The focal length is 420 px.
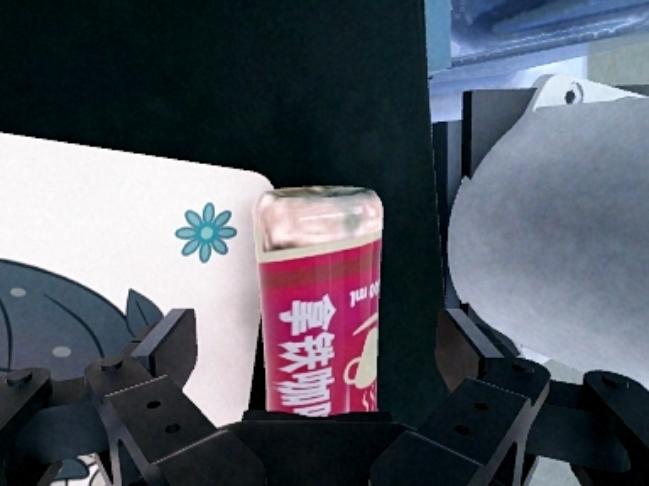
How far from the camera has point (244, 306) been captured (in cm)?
20.8

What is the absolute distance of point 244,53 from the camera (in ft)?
0.616

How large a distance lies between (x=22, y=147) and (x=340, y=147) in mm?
138

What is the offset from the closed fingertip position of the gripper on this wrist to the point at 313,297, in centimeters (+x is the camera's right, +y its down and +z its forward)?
(-0.1, -0.9, 1.1)

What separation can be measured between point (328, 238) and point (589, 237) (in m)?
0.115

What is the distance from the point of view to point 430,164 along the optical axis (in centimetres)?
23.6

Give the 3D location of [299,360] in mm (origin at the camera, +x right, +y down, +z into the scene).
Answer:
(-10, 49, 173)

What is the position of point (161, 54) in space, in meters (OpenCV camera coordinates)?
(-0.069, -0.080, 0.176)

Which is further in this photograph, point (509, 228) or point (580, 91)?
point (580, 91)

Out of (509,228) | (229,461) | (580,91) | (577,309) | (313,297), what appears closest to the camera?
(229,461)

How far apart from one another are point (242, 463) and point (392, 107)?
0.196 meters

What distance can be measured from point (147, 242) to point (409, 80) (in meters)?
0.155

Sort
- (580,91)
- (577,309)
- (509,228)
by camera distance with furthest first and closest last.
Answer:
(580,91) → (509,228) → (577,309)

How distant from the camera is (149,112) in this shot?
17.8cm

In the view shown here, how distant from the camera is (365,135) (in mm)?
218

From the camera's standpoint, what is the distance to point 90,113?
170 millimetres

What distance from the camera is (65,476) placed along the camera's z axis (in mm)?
192

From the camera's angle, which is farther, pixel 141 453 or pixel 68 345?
pixel 68 345

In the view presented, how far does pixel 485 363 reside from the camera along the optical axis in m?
0.111

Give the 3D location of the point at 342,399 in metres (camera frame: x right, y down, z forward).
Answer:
(0.007, 0.066, 0.178)

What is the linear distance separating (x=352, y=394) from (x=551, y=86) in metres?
0.205

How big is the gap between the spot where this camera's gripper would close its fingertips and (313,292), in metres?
0.016

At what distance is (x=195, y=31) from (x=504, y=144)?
17.1 cm

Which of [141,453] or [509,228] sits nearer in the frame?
[141,453]

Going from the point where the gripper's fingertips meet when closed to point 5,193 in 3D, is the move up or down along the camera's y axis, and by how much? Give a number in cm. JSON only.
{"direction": "up", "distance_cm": 5.1}

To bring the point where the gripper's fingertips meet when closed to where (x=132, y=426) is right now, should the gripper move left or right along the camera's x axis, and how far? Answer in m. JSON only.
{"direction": "left", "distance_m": 0.030}

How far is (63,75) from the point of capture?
164 mm
